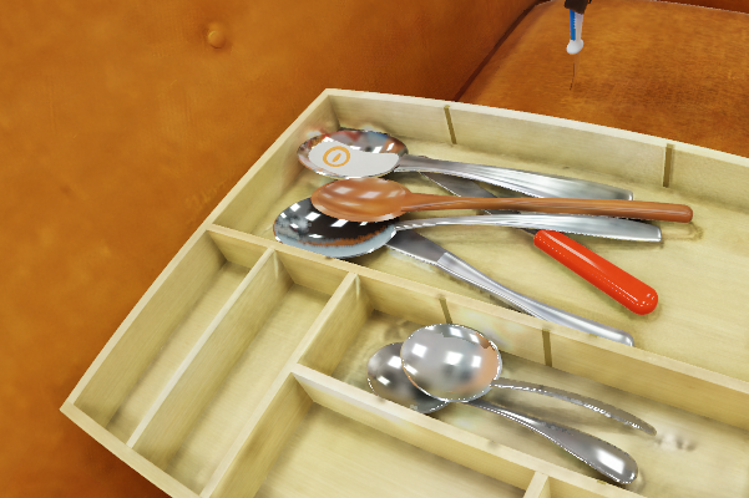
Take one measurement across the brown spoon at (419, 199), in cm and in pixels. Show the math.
True span ≈ 19.0 cm
Opposite edges: (310, 199), (621, 200)
Apparent span = √((621 − 310)² + (200 − 199)²) = 311 px
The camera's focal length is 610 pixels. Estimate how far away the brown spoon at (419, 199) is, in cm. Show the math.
Distance from the camera = focal length × true span / apparent span = 610 × 19.0 / 311 = 37.3 cm
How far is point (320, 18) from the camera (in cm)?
46.4
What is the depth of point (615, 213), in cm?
33.6
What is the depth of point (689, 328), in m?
0.30
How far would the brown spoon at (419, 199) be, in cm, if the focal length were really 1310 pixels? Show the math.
Distance from the camera = focal length × true span / apparent span = 1310 × 19.0 / 311 = 80.0 cm
